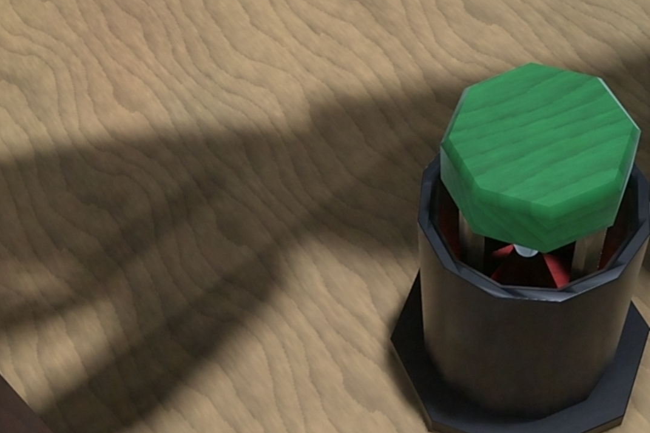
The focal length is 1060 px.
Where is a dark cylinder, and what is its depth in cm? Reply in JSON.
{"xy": [460, 335], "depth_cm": 23.4}
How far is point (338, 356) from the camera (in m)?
0.28
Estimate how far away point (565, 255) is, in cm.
26.6
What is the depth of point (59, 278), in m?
0.31
